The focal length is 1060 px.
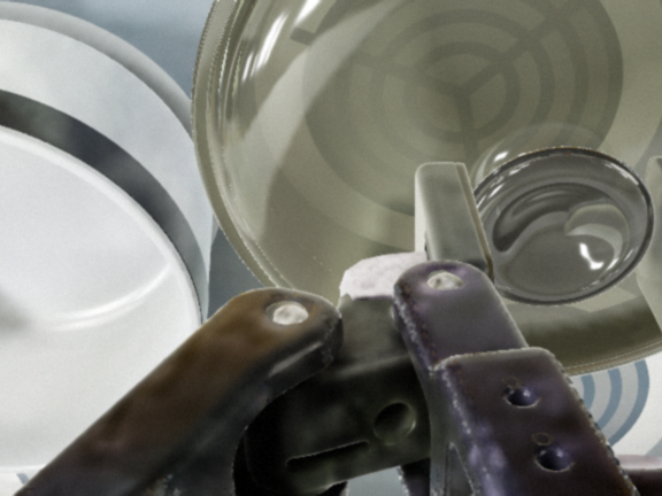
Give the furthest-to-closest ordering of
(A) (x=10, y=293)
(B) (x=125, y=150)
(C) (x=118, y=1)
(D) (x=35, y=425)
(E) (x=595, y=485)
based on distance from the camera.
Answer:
(A) (x=10, y=293) → (D) (x=35, y=425) → (C) (x=118, y=1) → (B) (x=125, y=150) → (E) (x=595, y=485)

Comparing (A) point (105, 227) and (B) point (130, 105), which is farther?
(A) point (105, 227)

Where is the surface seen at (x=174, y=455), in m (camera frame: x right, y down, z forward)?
(-0.014, 0.019, 0.098)

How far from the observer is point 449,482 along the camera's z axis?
0.103 metres

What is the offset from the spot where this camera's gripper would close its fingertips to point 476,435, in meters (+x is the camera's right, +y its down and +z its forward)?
(-0.022, 0.022, -0.078)

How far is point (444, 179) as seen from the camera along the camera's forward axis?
15.7 centimetres

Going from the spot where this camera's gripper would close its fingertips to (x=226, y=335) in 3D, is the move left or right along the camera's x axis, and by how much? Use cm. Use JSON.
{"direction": "left", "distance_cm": 4.6}

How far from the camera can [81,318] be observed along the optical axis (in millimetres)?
354

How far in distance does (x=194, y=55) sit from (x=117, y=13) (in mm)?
23

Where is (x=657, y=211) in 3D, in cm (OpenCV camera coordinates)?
(5.0, -0.6, 16.1)

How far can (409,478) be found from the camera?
0.420ft

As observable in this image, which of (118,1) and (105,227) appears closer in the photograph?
(118,1)

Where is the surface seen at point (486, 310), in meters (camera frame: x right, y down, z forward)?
(0.017, 0.007, 0.118)

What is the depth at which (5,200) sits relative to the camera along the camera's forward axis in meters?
0.326

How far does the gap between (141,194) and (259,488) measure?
5.58 inches

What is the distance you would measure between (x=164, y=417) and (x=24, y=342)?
264 mm

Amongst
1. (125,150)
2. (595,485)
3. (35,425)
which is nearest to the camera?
(595,485)

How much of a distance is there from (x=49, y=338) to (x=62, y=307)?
11 mm

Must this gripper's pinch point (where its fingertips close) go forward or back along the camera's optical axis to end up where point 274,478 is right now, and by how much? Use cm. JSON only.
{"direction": "back", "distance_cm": 4.6}

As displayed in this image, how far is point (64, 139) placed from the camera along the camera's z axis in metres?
0.249

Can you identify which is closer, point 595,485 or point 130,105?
point 595,485

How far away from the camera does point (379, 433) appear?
128mm

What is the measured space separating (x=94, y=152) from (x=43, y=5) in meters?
0.059

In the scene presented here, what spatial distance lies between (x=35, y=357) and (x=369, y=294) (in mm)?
237

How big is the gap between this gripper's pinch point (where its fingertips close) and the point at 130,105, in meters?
0.144

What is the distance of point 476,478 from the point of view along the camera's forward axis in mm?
90

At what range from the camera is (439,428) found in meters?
0.104
